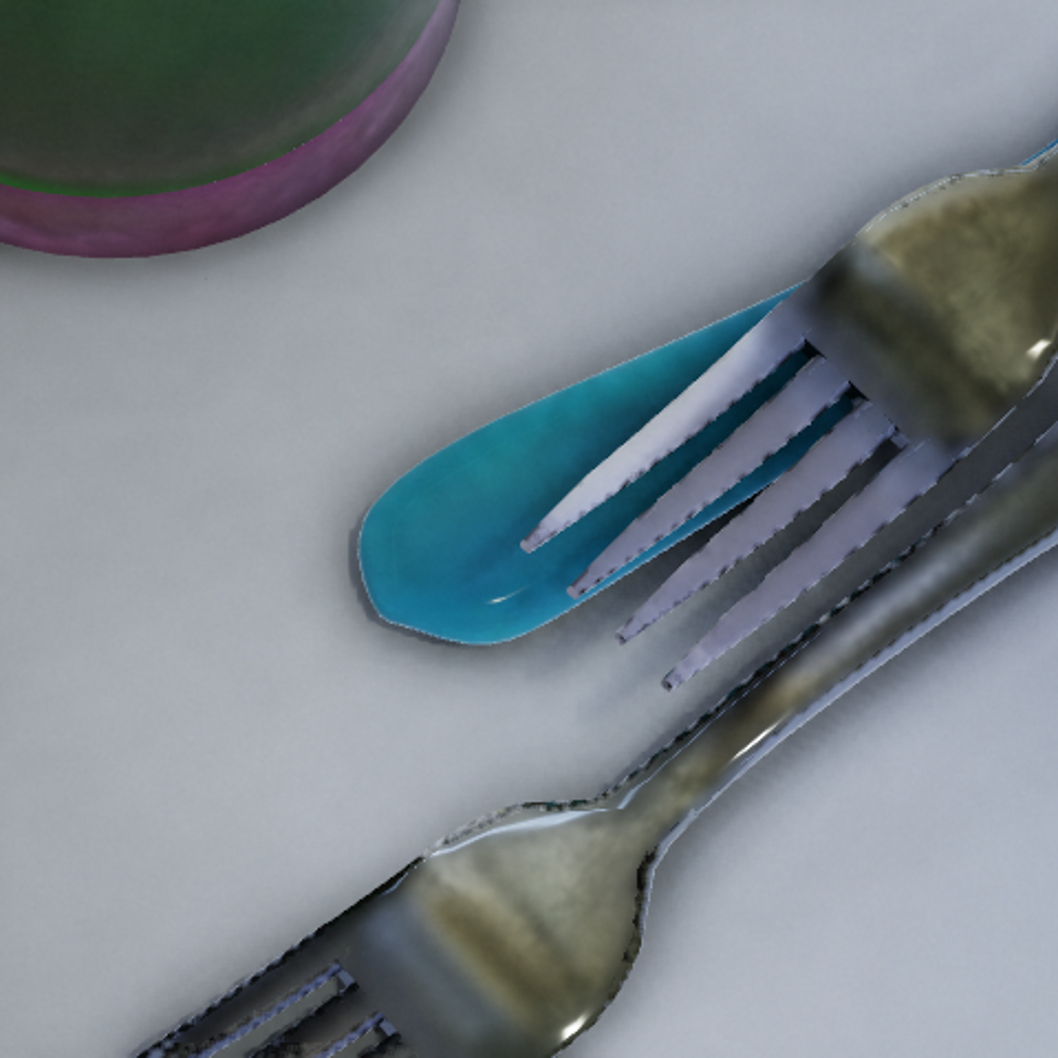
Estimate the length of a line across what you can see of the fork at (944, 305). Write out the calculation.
Actual span ~ 2.5 cm
Opposite edges: (870, 222), (1026, 396)
Span in pixels = sqrt((1026 - 870)**2 + (396 - 222)**2) = 234 px
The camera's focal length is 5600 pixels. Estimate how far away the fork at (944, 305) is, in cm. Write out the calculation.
Distance = focal length * actual span / span in pixels = 5600 * 2.5 / 234 = 59.8 cm
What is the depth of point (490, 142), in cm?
61.1
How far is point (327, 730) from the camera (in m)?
0.59
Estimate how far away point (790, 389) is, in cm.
58.8
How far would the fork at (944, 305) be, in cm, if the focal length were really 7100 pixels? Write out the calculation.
Distance = focal length * actual span / span in pixels = 7100 * 2.5 / 234 = 75.9 cm
